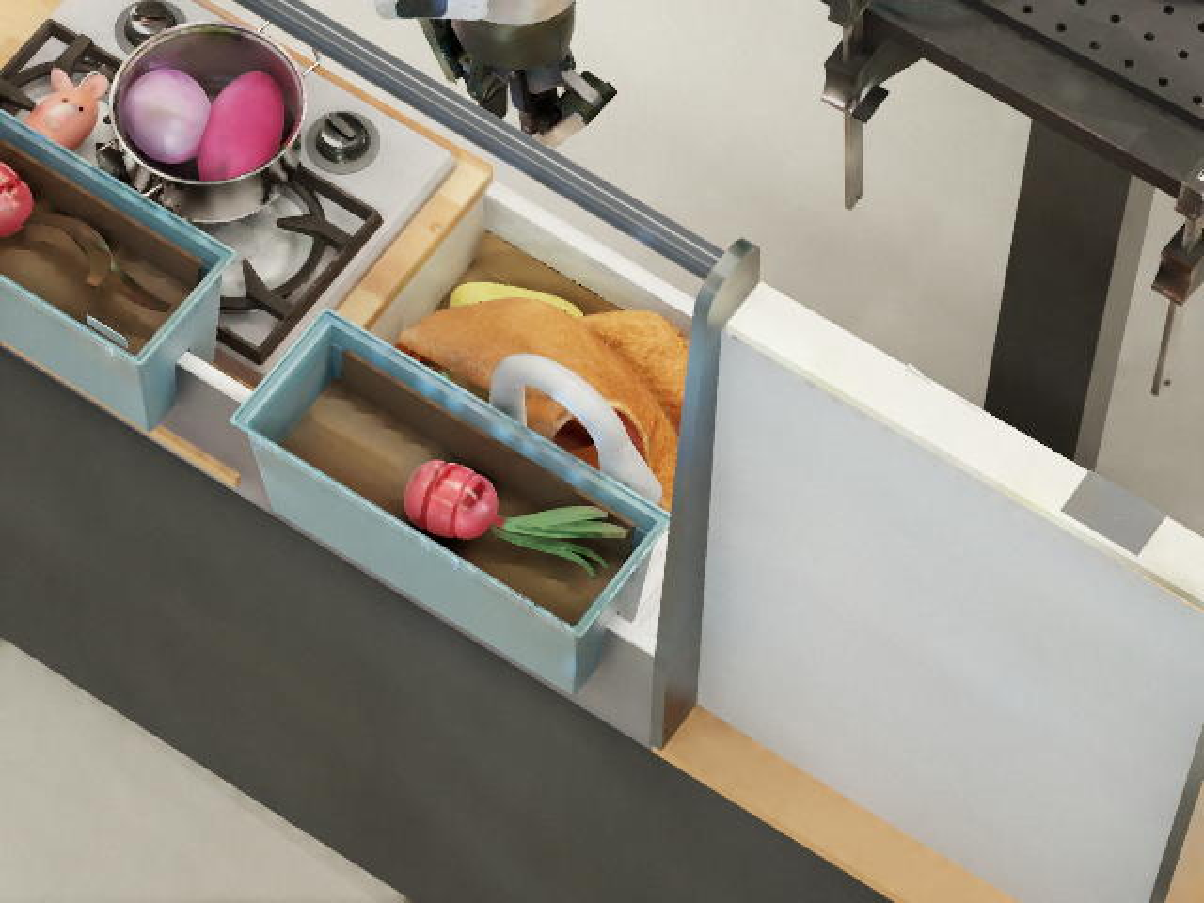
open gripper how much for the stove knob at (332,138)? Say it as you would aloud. Three centimetres
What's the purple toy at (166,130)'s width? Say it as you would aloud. Six centimetres
